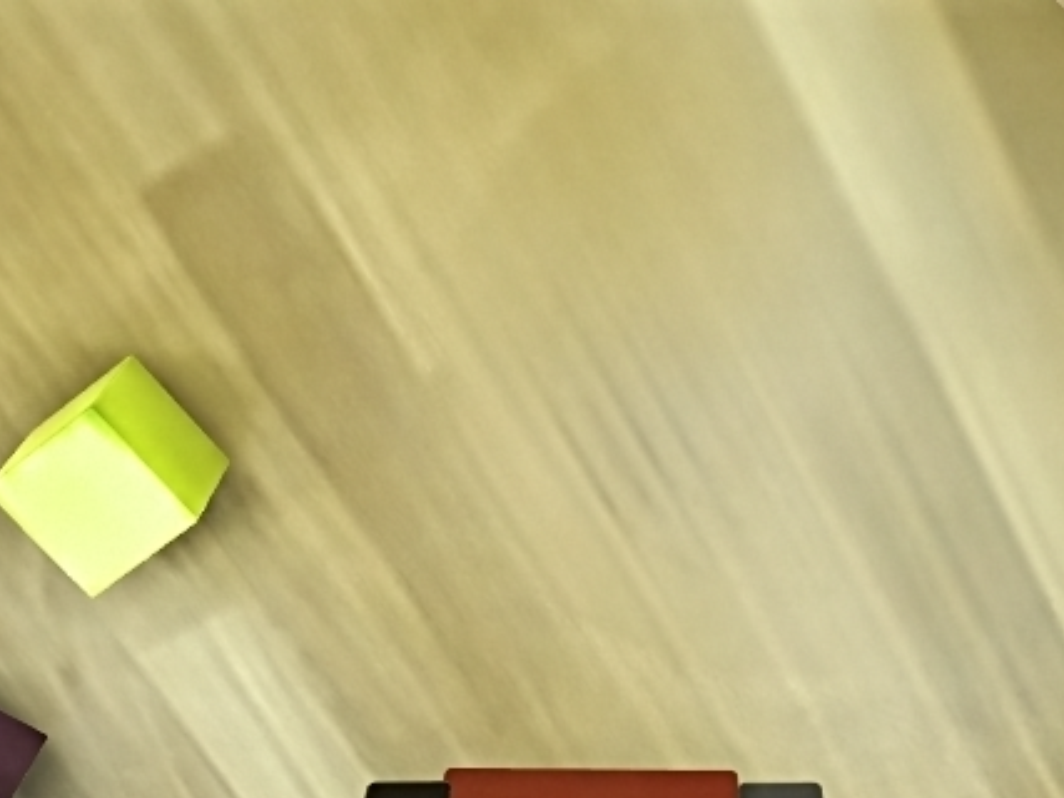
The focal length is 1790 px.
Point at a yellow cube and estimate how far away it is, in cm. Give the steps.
Location: (95, 462)
Edges: (40, 545), (185, 411)
Apparent span = √((185 - 40)² + (545 - 411)²) = 197 px
True span ≈ 3.5 cm
Distance = focal length × true span / apparent span = 1790 × 3.5 / 197 = 31.8 cm
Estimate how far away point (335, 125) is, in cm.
30.2
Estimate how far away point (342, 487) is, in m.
0.33
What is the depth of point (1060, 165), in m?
0.30
